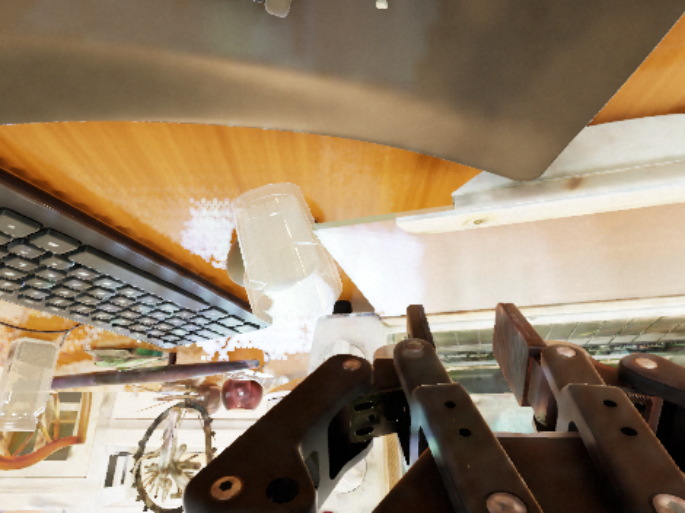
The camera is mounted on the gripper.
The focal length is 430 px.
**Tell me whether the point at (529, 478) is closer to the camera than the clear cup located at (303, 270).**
Yes.

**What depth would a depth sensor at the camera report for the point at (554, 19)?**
12.4 centimeters.

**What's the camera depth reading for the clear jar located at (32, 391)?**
50.8 centimeters.

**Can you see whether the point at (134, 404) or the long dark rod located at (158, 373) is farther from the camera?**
The point at (134, 404).

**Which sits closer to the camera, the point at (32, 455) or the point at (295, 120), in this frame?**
The point at (295, 120).

